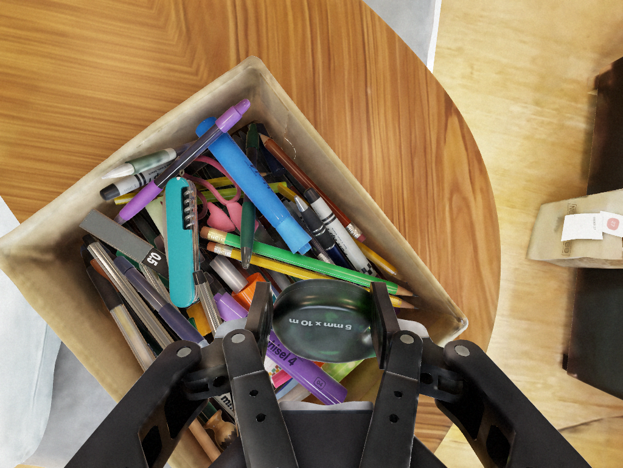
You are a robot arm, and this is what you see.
Estimate depth: pixel x=355, y=99. about 0.357 metres
Length of the straight line joining the blue marker at x=254, y=183 and the correction tape at x=322, y=328? about 0.127 metres
How far into the scene is the correction tape at x=322, y=328, counting from the camera? about 0.180 metres
